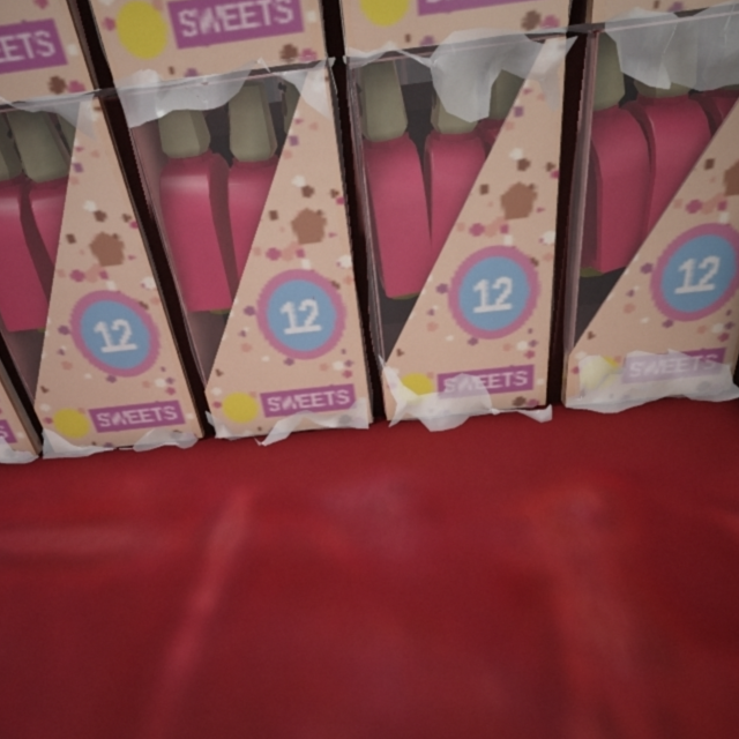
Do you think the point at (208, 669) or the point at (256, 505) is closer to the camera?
the point at (208, 669)
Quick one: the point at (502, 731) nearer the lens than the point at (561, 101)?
yes
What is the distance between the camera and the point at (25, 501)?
328 mm
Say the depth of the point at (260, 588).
266 mm
